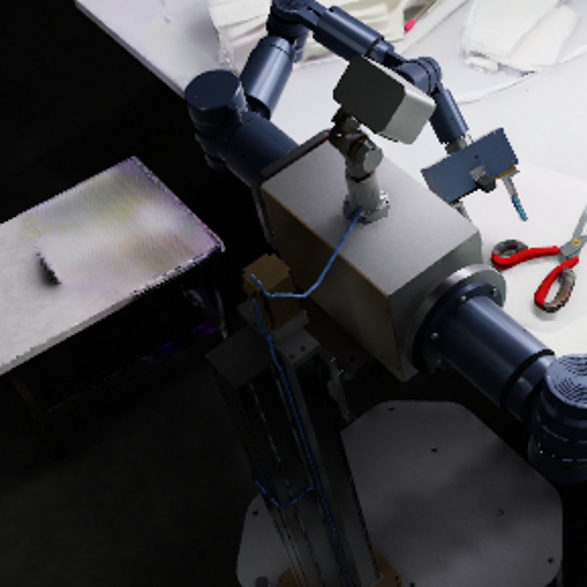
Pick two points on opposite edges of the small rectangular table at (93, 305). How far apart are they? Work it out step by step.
Physical size ≈ 49.6 cm
Edges: (24, 211), (142, 371)
Size in pixels = √((142 − 24)² + (371 − 211)²) = 199 px
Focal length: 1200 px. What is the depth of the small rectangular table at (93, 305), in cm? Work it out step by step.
Distance from the camera = focal length × physical size / size in pixels = 1200 × 49.6 / 199 = 299.1 cm
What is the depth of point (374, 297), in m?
1.620
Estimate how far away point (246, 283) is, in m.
1.630
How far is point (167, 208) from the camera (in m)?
2.945
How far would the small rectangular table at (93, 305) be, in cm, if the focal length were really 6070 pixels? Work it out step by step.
Distance from the camera = focal length × physical size / size in pixels = 6070 × 49.6 / 199 = 1512.9 cm
